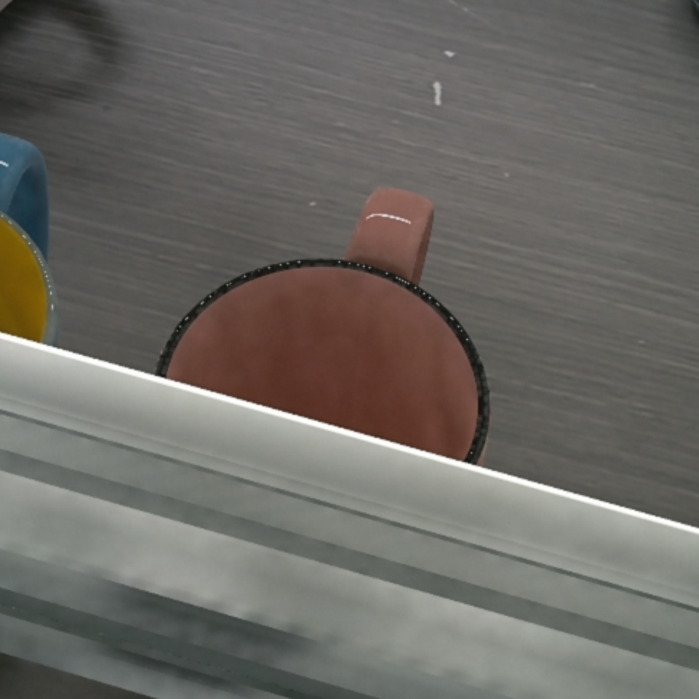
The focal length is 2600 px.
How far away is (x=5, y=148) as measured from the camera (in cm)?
72.3

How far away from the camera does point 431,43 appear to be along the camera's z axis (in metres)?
0.89

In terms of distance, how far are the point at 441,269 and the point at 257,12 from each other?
0.12 metres

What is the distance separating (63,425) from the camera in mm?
320

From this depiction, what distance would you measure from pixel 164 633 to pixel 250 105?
566 mm

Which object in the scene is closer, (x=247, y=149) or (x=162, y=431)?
(x=162, y=431)

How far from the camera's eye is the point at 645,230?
2.776 feet

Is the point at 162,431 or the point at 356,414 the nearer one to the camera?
the point at 162,431

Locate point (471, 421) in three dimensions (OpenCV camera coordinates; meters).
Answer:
(0.032, 0.019, 0.676)

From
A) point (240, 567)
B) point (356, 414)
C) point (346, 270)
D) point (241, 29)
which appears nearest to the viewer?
point (240, 567)

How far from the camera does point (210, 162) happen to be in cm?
85.4

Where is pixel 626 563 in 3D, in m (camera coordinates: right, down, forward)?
(0.033, 0.026, 0.312)

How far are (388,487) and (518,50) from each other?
58.5 centimetres

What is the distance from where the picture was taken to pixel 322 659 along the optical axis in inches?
12.10

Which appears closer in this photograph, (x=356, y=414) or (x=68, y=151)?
(x=356, y=414)

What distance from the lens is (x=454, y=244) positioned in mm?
840

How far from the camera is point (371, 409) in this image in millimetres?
739

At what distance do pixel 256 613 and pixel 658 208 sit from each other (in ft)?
1.84

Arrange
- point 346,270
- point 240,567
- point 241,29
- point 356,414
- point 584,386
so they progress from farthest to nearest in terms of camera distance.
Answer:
point 241,29 > point 584,386 > point 356,414 > point 346,270 > point 240,567

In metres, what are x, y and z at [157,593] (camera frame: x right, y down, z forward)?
(-0.023, 0.029, 0.307)

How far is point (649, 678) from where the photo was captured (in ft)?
1.00

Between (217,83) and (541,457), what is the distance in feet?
0.58
